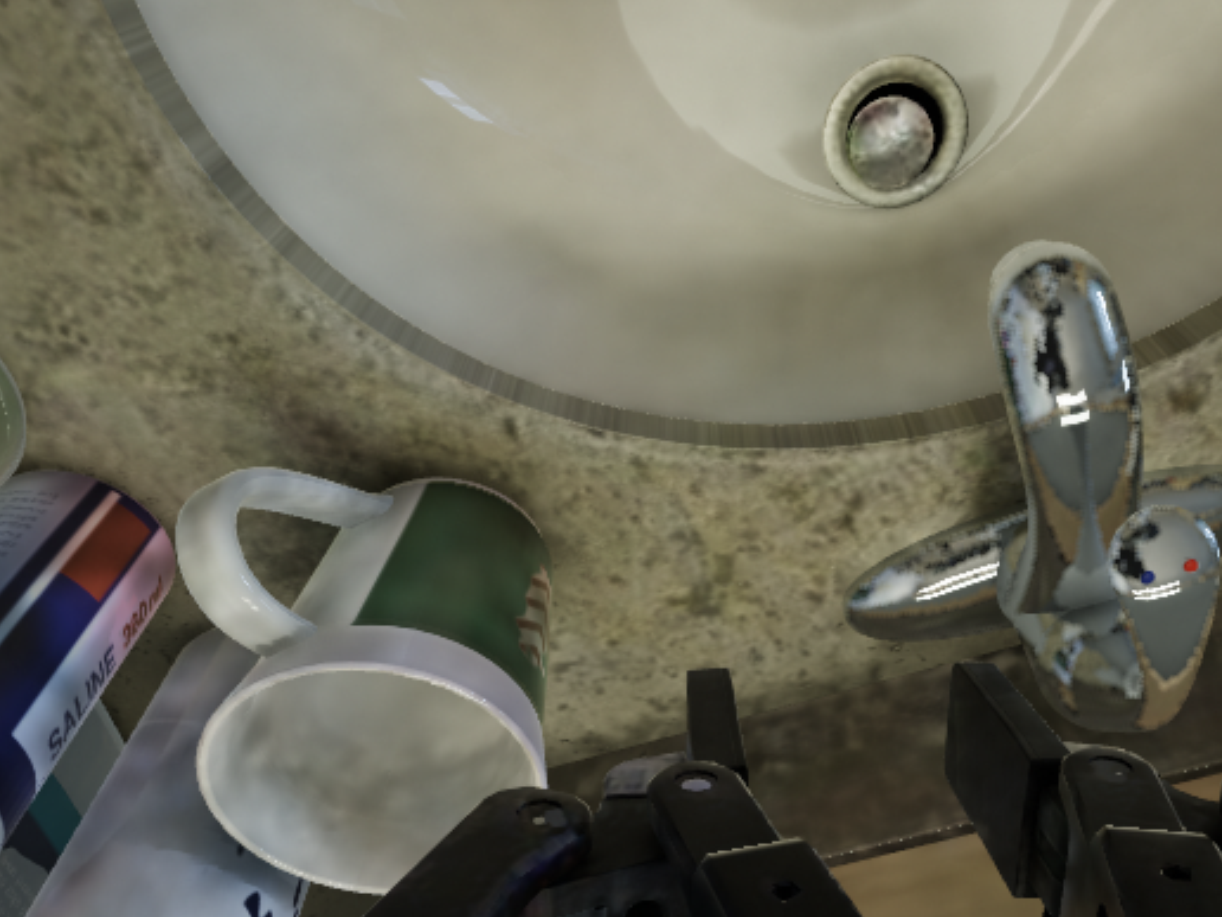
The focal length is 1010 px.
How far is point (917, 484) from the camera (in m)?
0.36
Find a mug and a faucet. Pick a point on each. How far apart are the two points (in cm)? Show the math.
Mug: pixel (372, 735), depth ≈ 33.5 cm
Faucet: pixel (1007, 560), depth ≈ 35.6 cm
Difference in the image plane ≈ 22.3 cm
Depth difference = 35.6 - 33.5 = 2.1 cm
Straight-line distance = √(difference in the image plane² + depth difference²) = √(22.3² + 2.1²) = 22.4 cm
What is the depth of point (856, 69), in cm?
41.8
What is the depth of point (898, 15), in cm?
40.7
